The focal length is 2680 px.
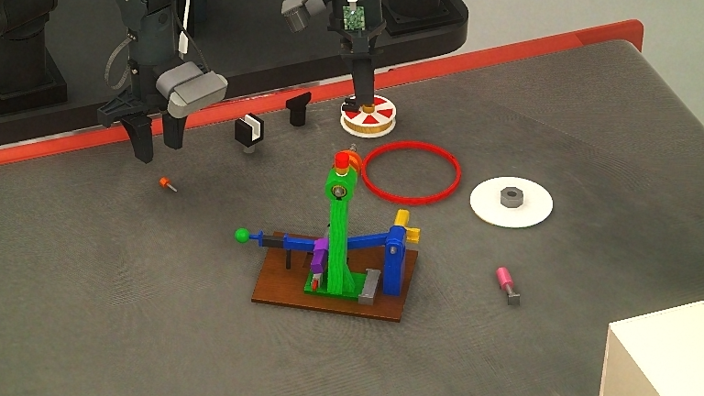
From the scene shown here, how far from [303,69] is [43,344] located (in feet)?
2.360

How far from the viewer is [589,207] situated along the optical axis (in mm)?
3378

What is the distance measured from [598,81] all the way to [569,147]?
16.0 centimetres

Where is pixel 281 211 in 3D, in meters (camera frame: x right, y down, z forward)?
(-0.088, 0.017, 3.351)

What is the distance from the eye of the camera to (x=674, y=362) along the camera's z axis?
250.3 centimetres

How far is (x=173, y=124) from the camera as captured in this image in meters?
3.349

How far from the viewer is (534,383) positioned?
3.102m

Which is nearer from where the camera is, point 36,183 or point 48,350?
point 48,350

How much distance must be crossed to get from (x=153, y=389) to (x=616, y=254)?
0.618 metres

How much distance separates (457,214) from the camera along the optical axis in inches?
132.16

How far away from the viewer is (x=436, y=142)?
3.479 metres

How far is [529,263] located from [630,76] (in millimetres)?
442

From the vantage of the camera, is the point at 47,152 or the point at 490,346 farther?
the point at 47,152

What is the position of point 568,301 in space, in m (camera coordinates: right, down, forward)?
(0.261, 0.124, 3.226)

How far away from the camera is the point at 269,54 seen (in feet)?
12.065

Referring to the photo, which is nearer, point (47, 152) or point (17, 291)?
point (17, 291)

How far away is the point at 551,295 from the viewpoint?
323.4 cm
